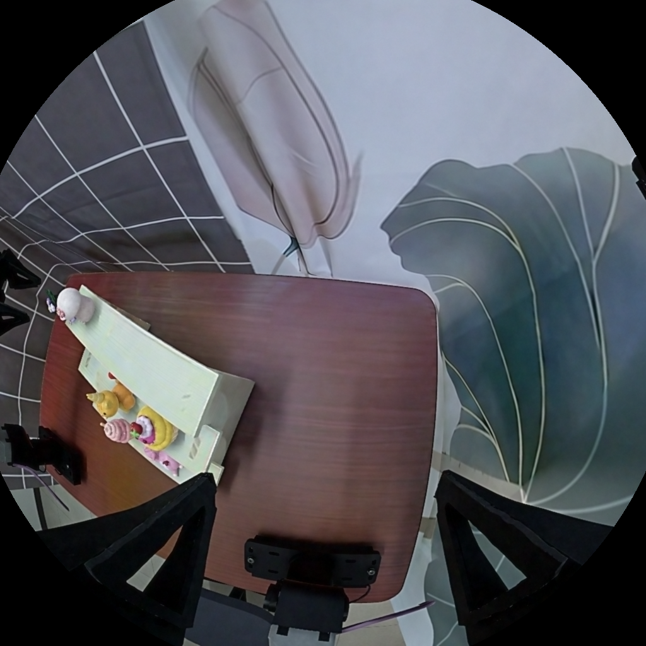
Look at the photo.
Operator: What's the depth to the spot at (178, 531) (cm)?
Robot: 27.3 centimetres.
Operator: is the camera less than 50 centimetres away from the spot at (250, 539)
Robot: Yes.
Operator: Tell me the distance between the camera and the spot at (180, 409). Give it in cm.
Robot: 18.8 centimetres.
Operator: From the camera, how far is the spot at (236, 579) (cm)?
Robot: 24.5 centimetres.
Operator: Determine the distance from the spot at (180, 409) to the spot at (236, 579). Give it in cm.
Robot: 38.7 centimetres.
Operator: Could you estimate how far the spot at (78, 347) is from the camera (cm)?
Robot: 38.2 centimetres.
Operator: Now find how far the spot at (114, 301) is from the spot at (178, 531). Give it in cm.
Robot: 49.8 centimetres.
